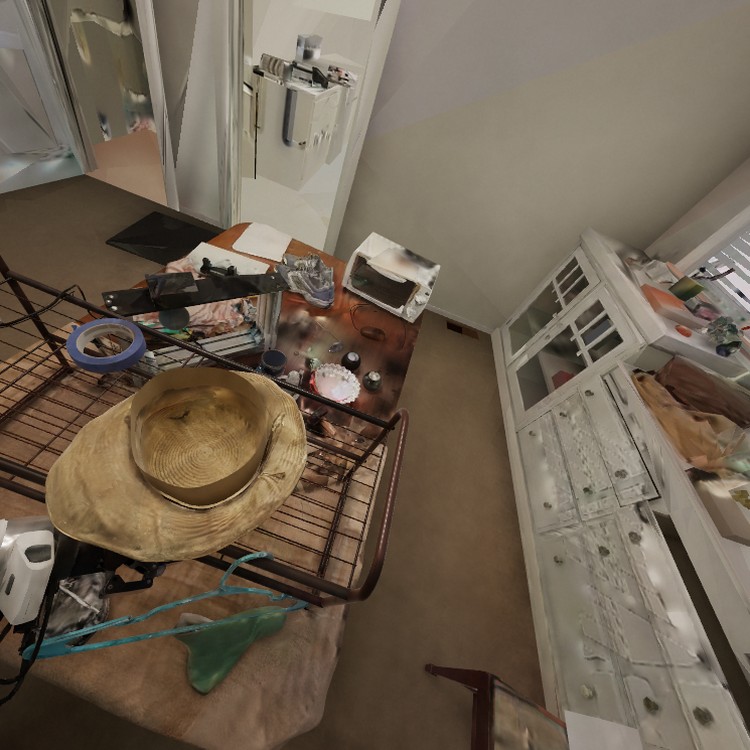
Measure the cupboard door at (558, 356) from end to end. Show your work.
Actual size ≈ 83.8 cm
Edge pixels: (510, 390), (620, 314)
Size in pixels = sqrt((620 - 510)^2 + (390 - 314)^2) = 134 px
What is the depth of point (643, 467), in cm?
124.5
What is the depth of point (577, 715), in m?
0.93
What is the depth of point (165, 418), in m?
0.49
